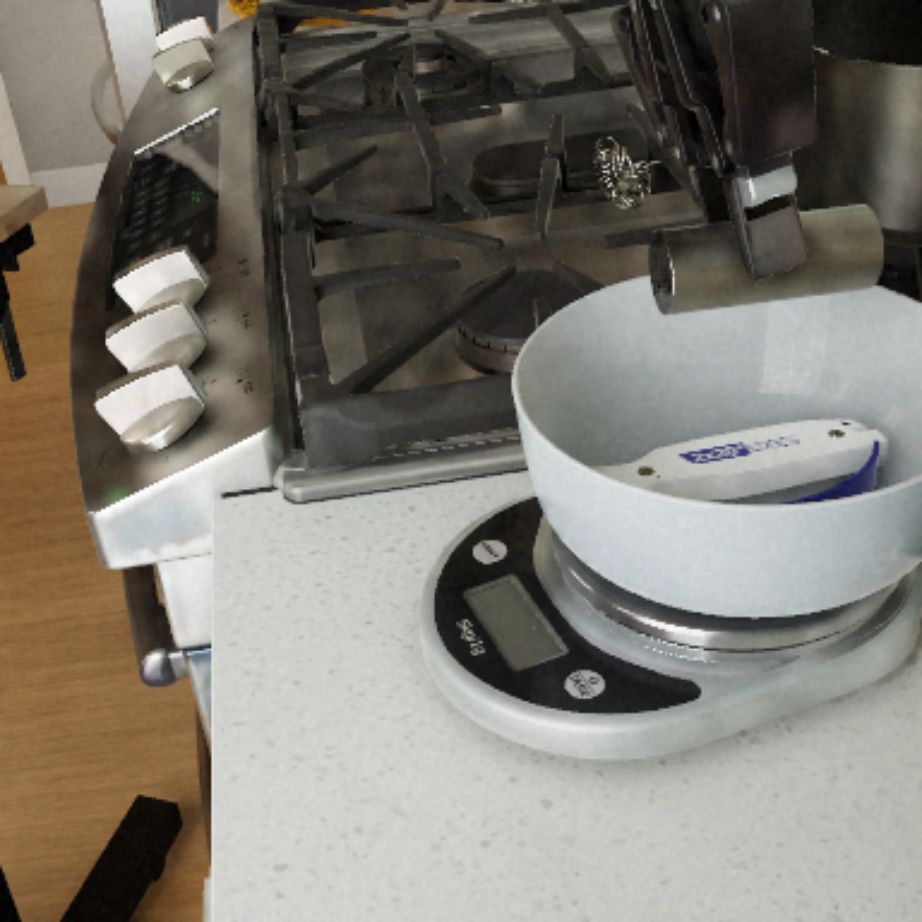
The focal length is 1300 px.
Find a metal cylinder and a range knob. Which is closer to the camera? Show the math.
Metal cylinder: pixel (709, 248), depth ≈ 45.9 cm
Range knob: pixel (166, 387), depth ≈ 66.0 cm
Compare the depths: 45.9 < 66.0
Closer: metal cylinder
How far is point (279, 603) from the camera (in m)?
0.577
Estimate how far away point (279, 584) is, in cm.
58.8
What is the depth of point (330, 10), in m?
1.206
